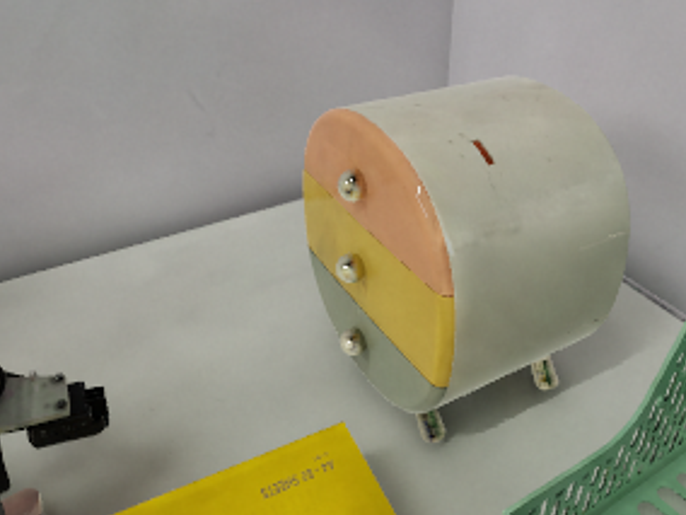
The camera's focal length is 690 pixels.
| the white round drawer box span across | 10.6 in. |
